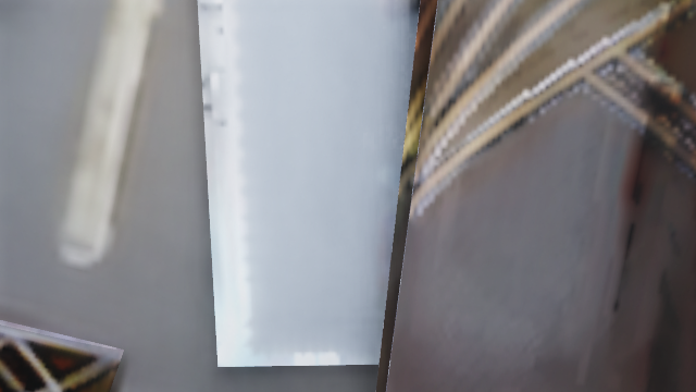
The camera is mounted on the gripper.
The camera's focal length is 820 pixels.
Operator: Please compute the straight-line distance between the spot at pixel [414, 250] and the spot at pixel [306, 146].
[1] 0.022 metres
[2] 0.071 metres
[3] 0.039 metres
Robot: 3
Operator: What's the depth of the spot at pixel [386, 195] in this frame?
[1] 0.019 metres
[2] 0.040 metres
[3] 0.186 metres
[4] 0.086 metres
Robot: 3
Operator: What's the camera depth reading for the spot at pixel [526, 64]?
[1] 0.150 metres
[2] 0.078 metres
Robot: 1
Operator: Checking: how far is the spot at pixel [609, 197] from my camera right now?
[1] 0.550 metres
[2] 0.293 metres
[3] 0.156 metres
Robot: 3
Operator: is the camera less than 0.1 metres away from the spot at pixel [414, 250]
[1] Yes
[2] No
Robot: 2
